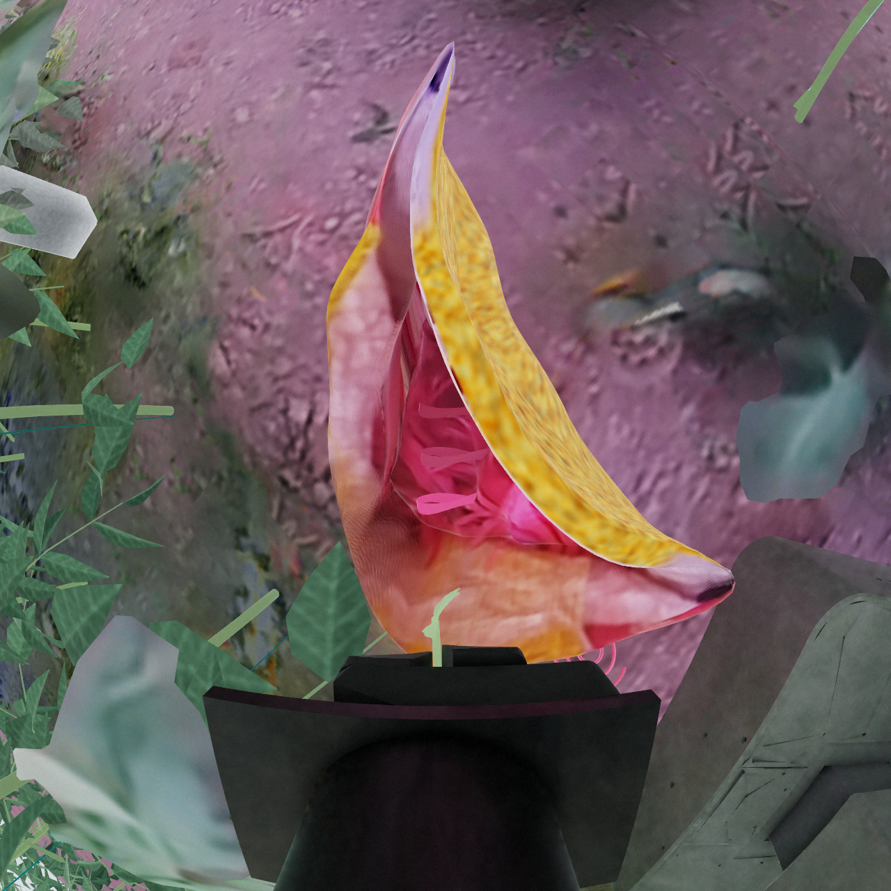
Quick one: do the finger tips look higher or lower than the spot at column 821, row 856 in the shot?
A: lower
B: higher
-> B
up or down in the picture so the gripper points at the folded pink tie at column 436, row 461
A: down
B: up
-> B
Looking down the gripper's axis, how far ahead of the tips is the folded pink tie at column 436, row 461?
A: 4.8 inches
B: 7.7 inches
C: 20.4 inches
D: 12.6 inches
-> B
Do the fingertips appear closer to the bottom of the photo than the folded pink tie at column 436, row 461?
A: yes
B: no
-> A
